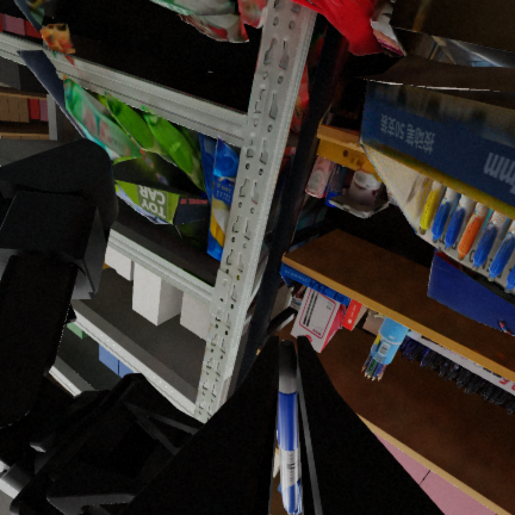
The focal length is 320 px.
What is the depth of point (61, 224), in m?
0.336
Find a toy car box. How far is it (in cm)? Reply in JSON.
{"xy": [173, 200], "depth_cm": 65.9}
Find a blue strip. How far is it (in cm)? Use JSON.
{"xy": [289, 272], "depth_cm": 69.9}
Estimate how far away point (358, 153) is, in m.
0.591
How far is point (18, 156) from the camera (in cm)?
126.3
